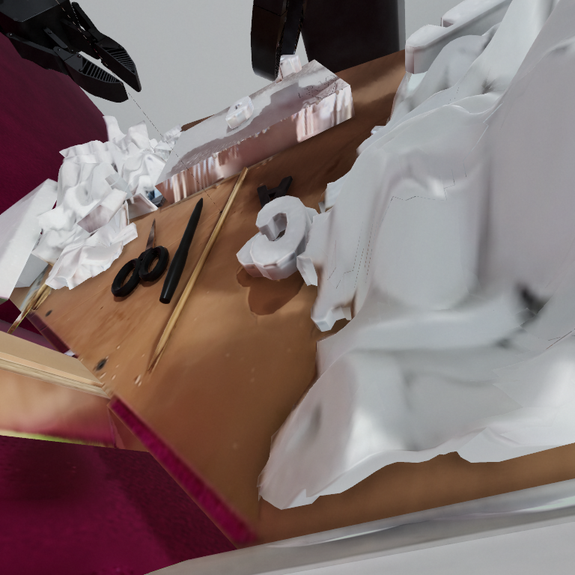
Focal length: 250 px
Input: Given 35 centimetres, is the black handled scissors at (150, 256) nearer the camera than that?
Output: Yes.
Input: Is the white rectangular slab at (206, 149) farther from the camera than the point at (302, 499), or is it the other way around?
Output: white rectangular slab at (206, 149)
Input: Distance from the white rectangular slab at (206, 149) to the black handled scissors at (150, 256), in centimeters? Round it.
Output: 16
